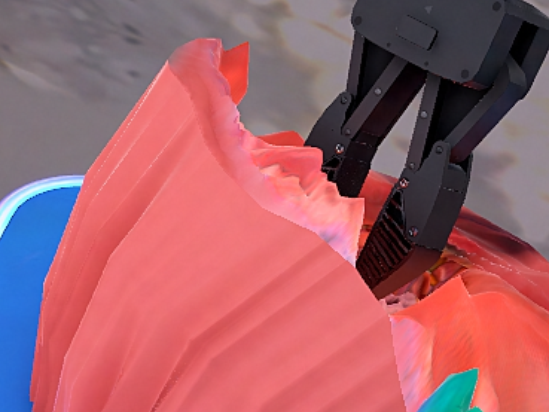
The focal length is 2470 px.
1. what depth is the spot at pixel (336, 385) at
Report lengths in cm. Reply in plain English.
113.5 centimeters, roughly.
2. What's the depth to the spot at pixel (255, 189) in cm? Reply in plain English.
It's 114.5 centimeters away.
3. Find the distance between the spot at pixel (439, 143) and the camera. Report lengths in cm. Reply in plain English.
118.6 centimeters.
